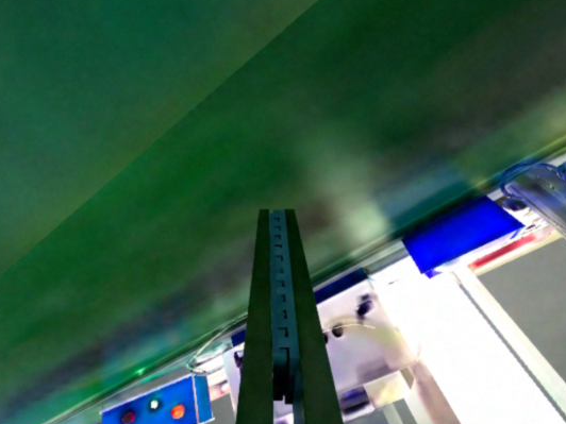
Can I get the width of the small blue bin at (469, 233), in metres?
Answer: 0.085 metres
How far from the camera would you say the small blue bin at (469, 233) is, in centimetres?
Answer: 40.3 centimetres
